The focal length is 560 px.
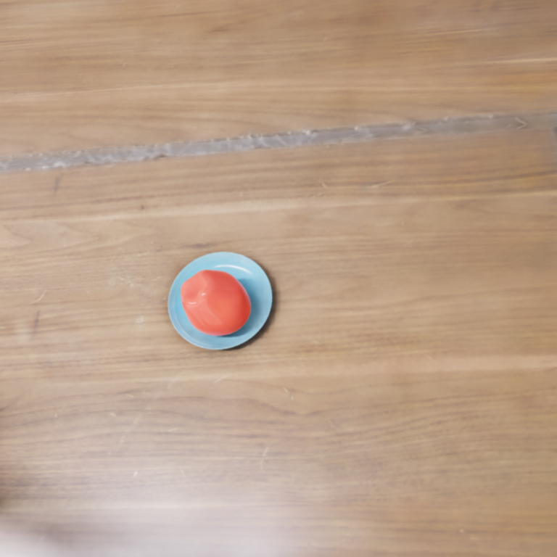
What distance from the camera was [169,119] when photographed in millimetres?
639

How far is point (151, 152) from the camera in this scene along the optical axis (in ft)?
2.04

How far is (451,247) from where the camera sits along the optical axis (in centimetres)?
54.8

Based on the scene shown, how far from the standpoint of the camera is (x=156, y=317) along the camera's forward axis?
0.54 meters

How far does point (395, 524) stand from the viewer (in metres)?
0.45

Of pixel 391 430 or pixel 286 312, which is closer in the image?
pixel 391 430

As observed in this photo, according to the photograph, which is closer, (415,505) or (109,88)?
(415,505)

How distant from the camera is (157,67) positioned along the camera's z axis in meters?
0.67

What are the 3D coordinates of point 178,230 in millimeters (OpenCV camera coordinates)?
(-103, -49, 578)

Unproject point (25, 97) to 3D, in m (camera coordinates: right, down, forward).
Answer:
(-0.300, -0.214, 0.668)

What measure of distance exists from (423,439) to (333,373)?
94 millimetres

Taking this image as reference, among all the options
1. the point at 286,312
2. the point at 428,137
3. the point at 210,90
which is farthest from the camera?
the point at 210,90

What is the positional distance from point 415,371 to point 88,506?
0.30 m

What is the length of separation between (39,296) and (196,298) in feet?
0.61

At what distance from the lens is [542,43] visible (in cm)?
64.5

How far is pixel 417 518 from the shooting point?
1.483 feet

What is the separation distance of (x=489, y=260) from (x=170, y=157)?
1.139 ft
